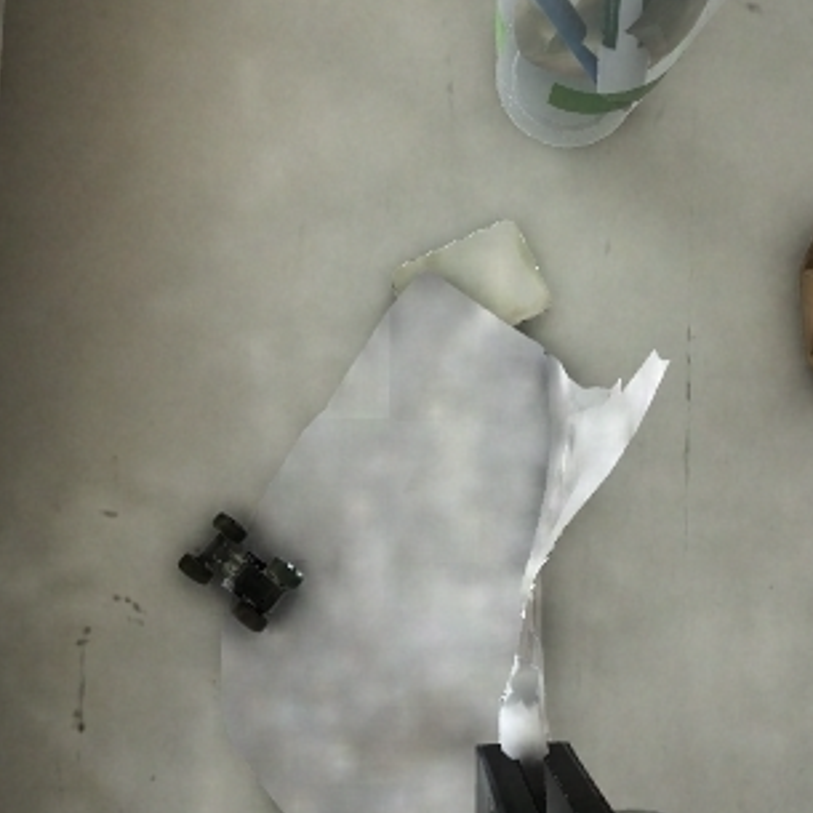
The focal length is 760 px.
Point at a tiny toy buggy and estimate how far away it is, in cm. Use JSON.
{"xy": [246, 585], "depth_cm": 26.0}
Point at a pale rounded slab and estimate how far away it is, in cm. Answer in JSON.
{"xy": [513, 294], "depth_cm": 28.0}
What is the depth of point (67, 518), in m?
0.273
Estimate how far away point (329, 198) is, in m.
0.281
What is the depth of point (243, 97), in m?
0.282
